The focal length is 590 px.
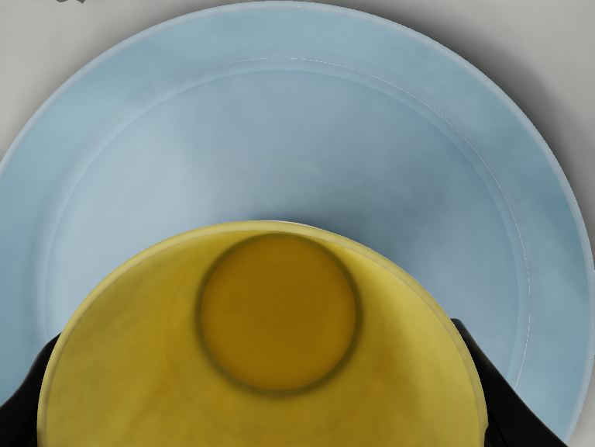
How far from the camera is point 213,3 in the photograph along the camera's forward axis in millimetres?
183

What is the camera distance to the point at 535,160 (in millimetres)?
170

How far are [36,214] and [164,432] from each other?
0.272 feet

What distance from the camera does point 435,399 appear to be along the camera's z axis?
0.12 meters

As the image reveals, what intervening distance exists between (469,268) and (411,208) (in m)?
0.03

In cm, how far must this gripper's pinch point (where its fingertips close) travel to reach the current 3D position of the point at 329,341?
5.0

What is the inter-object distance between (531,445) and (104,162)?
0.14 meters

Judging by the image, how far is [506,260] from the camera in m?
0.19

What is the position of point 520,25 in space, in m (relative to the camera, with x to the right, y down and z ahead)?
(0.069, -0.061, 0.184)

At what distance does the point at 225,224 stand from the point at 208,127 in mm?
95

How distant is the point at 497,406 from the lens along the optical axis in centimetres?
10.3

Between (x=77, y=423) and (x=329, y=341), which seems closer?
(x=77, y=423)

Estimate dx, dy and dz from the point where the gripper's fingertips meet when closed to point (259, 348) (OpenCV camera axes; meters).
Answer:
(-0.006, 0.010, 0.047)

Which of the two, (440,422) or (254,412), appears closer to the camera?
(440,422)

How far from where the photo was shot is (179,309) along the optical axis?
0.543 feet

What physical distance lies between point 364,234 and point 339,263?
0.051 feet

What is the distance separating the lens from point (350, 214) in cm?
18.7

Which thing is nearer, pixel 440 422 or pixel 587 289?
pixel 440 422

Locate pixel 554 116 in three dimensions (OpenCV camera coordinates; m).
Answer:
(0.081, -0.034, 0.187)

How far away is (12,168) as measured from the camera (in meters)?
0.17

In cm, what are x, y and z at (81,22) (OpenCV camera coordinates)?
(-6.7, -6.2, 18.3)

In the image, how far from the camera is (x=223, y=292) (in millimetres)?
180

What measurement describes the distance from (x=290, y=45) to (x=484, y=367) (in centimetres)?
11.0

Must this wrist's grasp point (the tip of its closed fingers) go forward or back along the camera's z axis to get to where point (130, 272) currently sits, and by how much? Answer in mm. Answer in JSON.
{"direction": "back", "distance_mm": 35}

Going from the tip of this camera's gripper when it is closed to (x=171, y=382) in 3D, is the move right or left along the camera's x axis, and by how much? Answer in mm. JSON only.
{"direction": "left", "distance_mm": 27}
